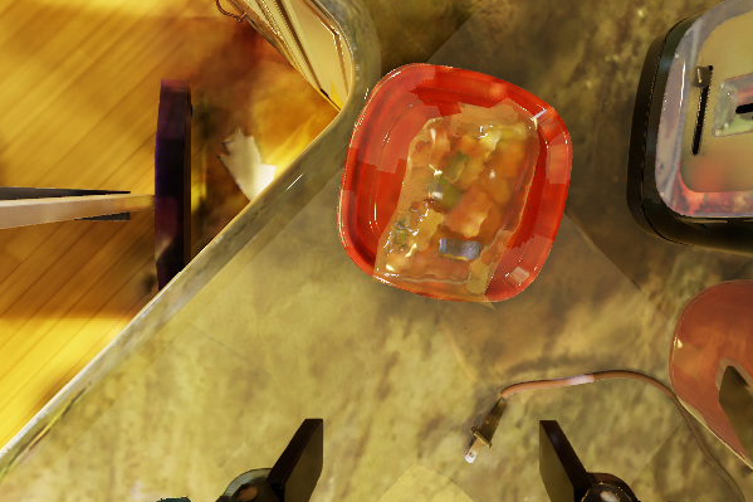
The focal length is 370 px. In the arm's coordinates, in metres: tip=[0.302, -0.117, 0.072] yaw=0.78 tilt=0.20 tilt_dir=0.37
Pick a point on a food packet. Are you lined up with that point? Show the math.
Food packet: pixel (461, 223)
Spot straight below the gripper: (405, 329)
Offset right in the image ~ 0.032 m
Offset up in the image ~ 0.079 m
Image right, in the arm's axes = (cos(yaw), sin(yaw)) = (cos(0.78), sin(0.78)) = (0.711, 0.703)
Image up, in the arm's axes = (-sin(yaw), cos(yaw)) = (-0.703, 0.711)
Move = offset right * image right + offset up * image up = 0.032 * (0.711, 0.703) + 0.079 * (-0.703, 0.711) = (-0.033, 0.079) m
Target = tip + move = (0.302, -0.117) + (-0.033, 0.079) = (0.269, -0.038) m
Distance to move = sqrt((-0.033)**2 + 0.079**2) = 0.086 m
Lined up (within 0.02 m)? 0.086 >= 0.02, so no
